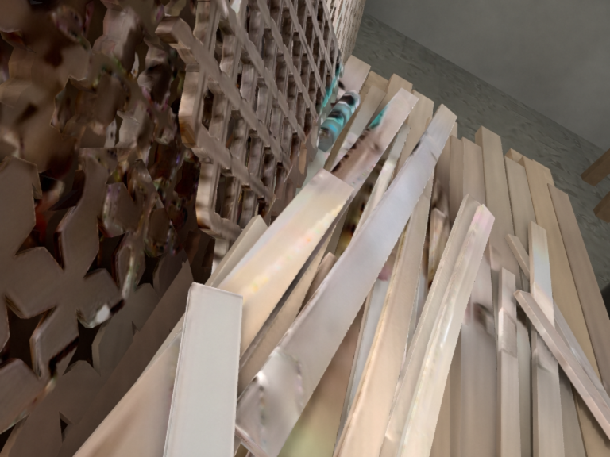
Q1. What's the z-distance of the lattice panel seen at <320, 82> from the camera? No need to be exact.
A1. 68 cm

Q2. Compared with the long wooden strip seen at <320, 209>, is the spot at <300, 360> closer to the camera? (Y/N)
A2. Y

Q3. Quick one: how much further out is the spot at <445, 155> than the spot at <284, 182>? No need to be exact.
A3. 24 cm

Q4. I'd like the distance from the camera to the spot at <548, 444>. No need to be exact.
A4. 47 cm

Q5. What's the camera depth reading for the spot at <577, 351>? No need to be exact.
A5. 62 cm

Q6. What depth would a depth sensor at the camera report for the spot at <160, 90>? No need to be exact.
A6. 45 cm

